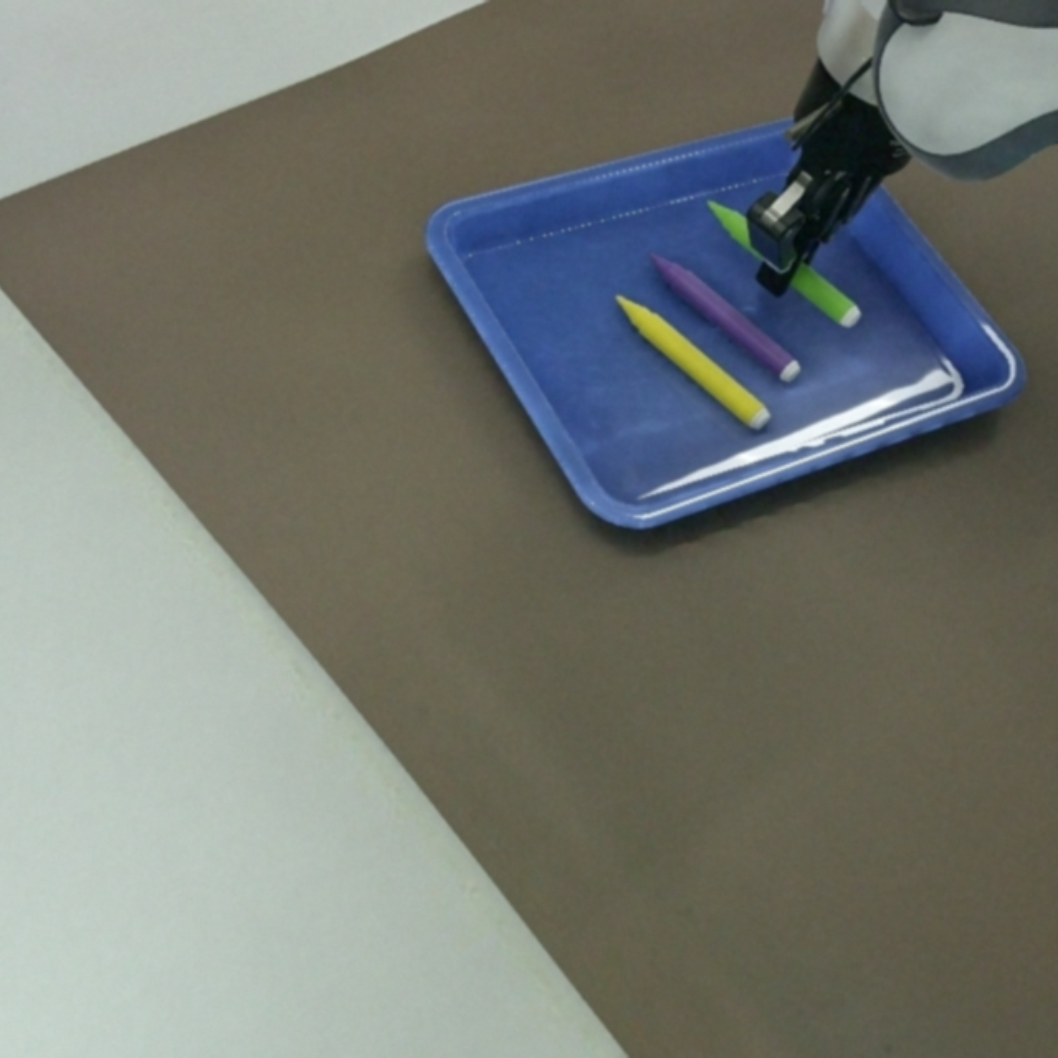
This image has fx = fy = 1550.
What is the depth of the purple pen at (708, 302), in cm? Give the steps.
Actual span ≈ 12.7 cm
Edge pixels: (649, 254), (795, 375)
Apparent span = √((795 - 649)² + (375 - 254)²) = 190 px
Distance from the camera = focal length · actual span / apparent span = 1550 · 12.7 / 190 = 103.6 cm
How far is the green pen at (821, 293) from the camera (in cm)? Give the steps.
Actual span ≈ 5.0 cm
Edge pixels: (795, 272), (856, 321)
Apparent span = √((856 - 795)² + (321 - 272)²) = 78 px
Distance from the camera = focal length · actual span / apparent span = 1550 · 5.0 / 78 = 99.4 cm
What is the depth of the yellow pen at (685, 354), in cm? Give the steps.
Actual span ≈ 12.8 cm
Edge pixels: (616, 296), (765, 423)
Apparent span = √((765 - 616)² + (423 - 296)²) = 196 px
Distance from the camera = focal length · actual span / apparent span = 1550 · 12.8 / 196 = 101.2 cm
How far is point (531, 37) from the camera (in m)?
1.148
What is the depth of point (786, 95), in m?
1.157
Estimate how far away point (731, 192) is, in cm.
108.6
